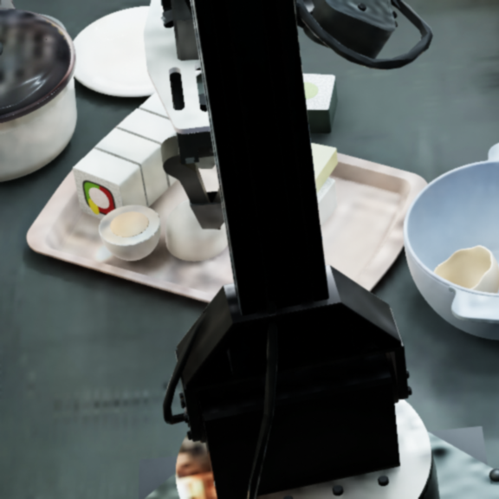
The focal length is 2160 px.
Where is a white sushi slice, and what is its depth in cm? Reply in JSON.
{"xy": [139, 152], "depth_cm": 133.7}
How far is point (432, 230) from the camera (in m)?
1.290
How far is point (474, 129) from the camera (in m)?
1.402
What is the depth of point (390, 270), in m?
1.305
